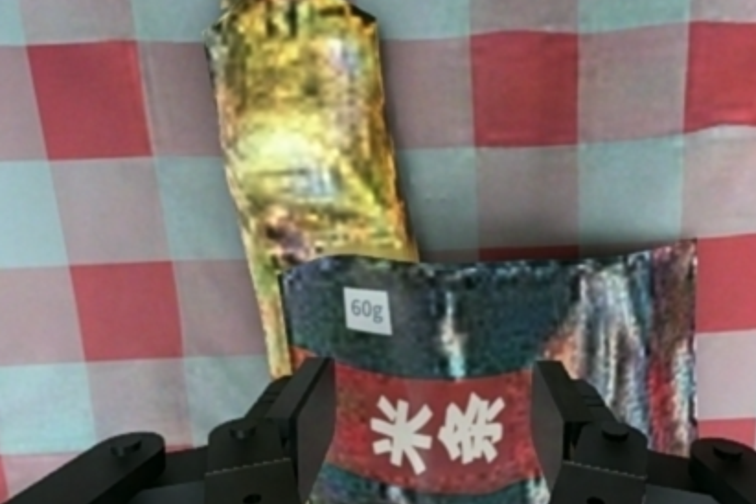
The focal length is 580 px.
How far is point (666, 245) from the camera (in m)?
0.228
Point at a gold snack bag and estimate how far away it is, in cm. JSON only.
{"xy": [282, 72], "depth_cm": 19.2}
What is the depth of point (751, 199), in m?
0.225
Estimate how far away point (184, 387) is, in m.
0.236
